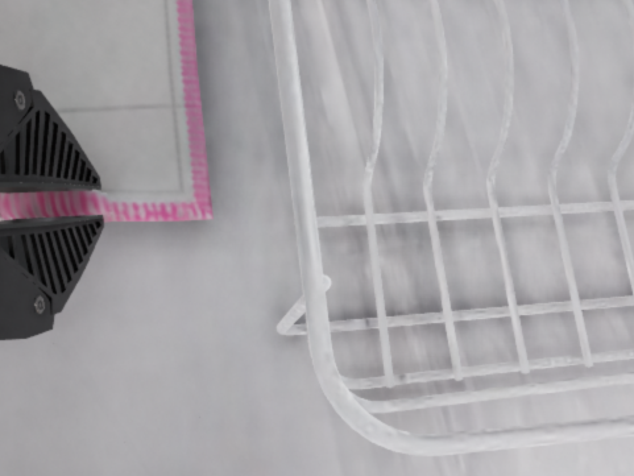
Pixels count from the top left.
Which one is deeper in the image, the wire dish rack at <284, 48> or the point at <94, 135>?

The point at <94, 135>

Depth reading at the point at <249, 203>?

25.9 cm

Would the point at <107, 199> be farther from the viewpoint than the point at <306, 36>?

No

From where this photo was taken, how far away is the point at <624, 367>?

27.2 cm

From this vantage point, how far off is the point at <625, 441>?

26.2 cm

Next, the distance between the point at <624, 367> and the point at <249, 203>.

17.7 cm

